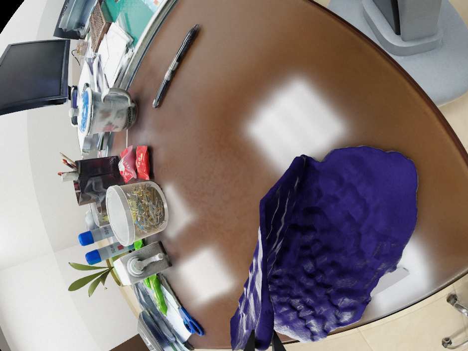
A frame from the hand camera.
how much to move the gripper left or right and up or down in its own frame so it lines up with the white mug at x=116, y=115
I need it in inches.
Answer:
It's 9.6 in left and 7.4 in up.
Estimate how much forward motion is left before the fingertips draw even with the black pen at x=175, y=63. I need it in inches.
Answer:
6.7 in from the fingertips.
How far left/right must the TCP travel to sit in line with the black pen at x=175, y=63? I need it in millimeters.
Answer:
From here, 120 mm left.
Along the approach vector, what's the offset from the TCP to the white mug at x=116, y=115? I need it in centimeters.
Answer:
Around 20.4 cm to go.
